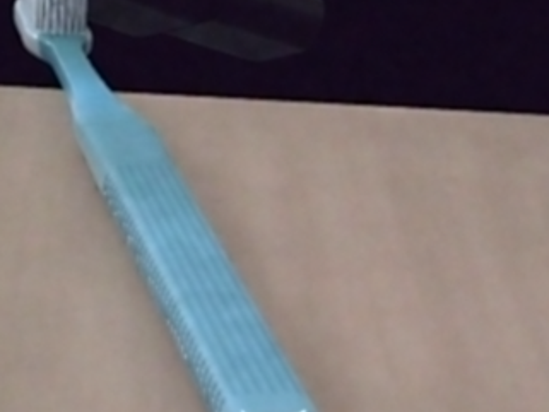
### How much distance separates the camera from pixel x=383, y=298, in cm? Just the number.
26.5

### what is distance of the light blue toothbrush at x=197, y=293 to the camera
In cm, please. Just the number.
24.5

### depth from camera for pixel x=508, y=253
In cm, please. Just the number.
28.4

